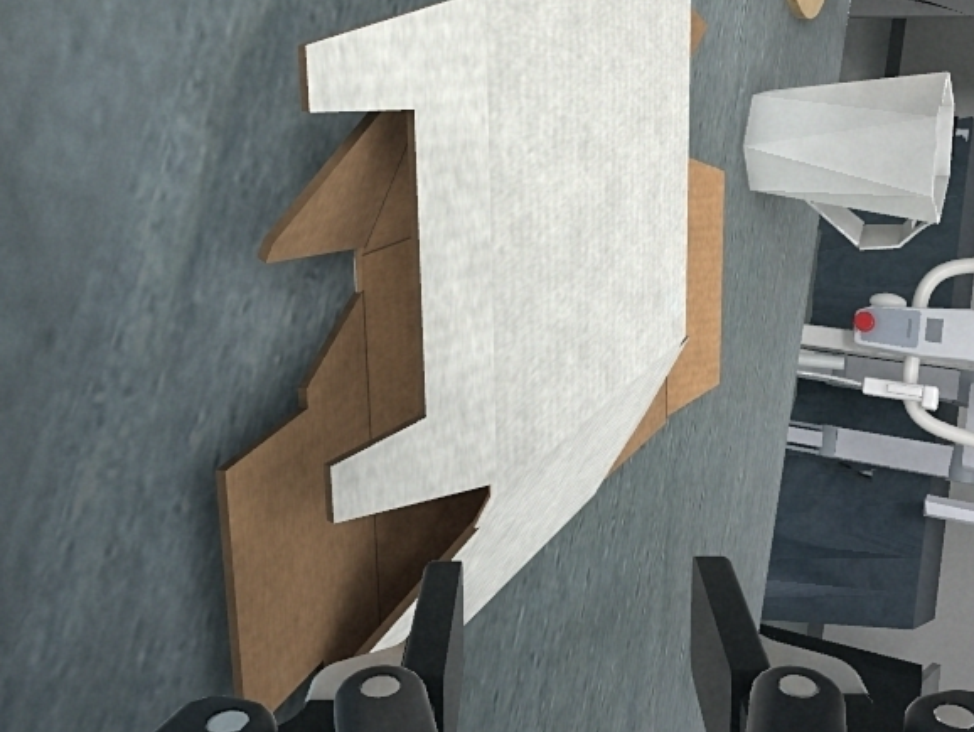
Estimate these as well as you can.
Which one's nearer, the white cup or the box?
the box
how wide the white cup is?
11.7 cm
